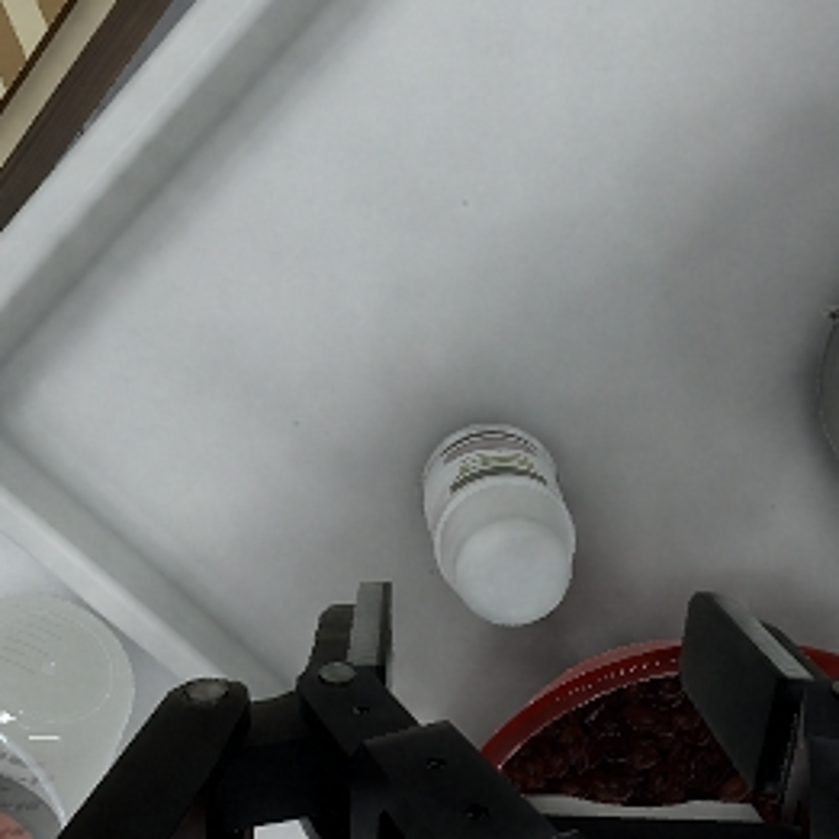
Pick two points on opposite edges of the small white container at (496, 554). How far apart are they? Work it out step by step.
Real span ≈ 3.6 cm
Edges: (434, 545), (565, 502)
Span in the image = √((565 - 434)² + (545 - 502)²) = 138 px
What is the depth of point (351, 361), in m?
0.245
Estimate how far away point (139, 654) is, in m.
0.285
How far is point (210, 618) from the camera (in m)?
0.267
